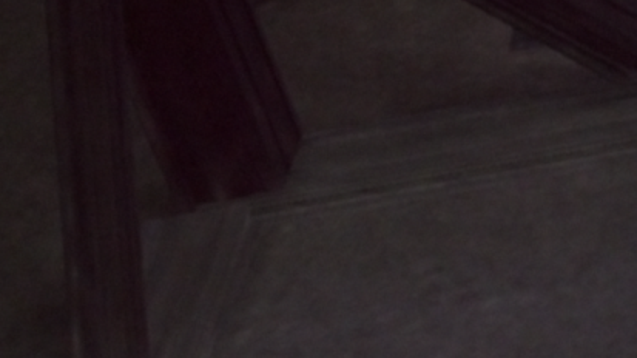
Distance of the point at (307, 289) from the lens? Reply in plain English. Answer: The point at (307, 289) has a depth from the camera of 2.05 meters.
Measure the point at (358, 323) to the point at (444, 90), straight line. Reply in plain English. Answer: The straight-line distance between the point at (358, 323) and the point at (444, 90) is 0.29 meters.
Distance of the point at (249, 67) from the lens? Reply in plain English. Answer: Relative to the camera, the point at (249, 67) sits at a depth of 2.11 meters.
